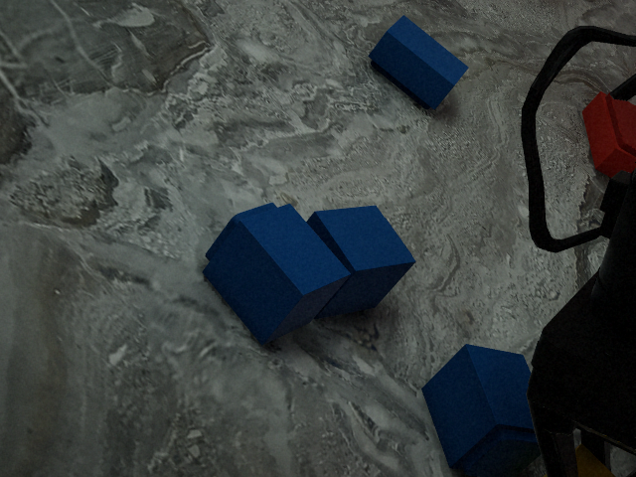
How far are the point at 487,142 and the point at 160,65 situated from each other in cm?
21.6

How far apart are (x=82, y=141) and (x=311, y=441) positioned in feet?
0.510

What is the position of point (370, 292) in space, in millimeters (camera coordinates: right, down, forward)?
(22, 23, 495)

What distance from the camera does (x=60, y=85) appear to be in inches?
19.69

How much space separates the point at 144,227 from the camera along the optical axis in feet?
1.537

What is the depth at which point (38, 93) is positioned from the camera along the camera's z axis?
0.489m

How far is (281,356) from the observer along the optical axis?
1.512 ft

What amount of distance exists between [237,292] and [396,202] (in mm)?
149

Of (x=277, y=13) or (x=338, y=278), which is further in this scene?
(x=277, y=13)

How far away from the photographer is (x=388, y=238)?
1.624ft

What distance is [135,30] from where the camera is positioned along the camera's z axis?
560 mm

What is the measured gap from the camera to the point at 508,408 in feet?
1.511

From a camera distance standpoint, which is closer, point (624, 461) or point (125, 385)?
point (125, 385)

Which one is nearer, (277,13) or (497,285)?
(497,285)

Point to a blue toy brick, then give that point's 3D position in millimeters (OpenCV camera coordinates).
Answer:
[421,55], at (57, -101, 651)

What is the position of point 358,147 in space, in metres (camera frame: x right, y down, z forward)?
(0.020, -0.046, 0.599)

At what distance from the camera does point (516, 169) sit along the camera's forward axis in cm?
67.8

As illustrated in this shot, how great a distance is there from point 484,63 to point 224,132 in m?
0.266
